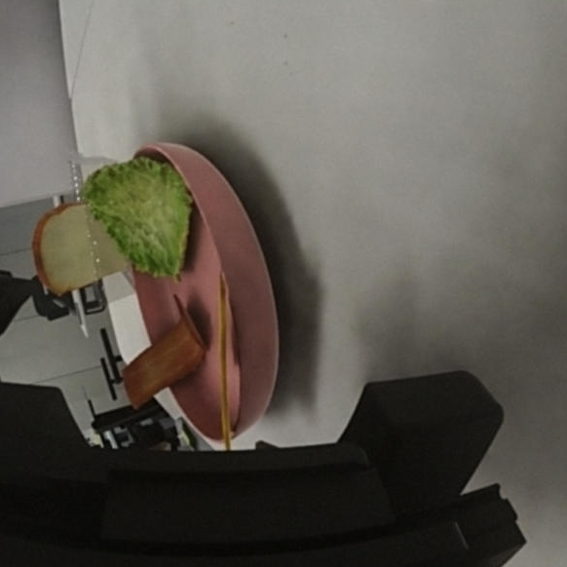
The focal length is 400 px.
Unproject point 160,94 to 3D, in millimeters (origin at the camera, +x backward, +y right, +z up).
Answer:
(-279, -94, 150)

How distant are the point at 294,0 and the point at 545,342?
0.501ft

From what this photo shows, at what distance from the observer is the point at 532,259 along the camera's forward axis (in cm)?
9.4

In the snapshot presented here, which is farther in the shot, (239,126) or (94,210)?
(94,210)

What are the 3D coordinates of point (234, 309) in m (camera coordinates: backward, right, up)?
(-0.174, -0.022, -0.011)

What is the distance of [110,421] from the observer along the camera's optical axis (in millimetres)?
1622

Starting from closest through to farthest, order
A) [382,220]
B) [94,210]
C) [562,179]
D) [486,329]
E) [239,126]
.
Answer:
[562,179] → [486,329] → [382,220] → [239,126] → [94,210]

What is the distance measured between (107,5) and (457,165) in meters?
0.456

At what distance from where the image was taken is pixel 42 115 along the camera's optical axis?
27.85 inches

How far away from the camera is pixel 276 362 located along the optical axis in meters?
0.202

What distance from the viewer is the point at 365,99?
0.415ft

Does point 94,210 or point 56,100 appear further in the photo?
point 56,100

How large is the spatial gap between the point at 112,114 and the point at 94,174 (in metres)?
0.231

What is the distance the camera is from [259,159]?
0.191m

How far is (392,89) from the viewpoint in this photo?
0.381 feet

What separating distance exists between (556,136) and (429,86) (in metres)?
0.042

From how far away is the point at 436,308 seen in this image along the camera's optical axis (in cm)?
12.7
